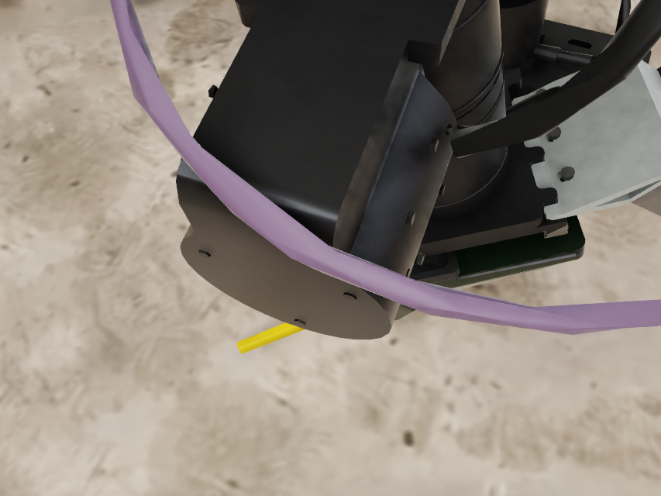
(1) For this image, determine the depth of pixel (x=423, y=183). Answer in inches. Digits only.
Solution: 6.6
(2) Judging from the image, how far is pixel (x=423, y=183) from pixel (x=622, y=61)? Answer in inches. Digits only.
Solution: 2.1
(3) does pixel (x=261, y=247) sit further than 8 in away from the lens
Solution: Nope
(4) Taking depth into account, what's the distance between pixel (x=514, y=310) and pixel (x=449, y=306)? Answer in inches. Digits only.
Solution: 0.5
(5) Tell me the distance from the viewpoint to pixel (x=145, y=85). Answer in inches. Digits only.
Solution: 5.0
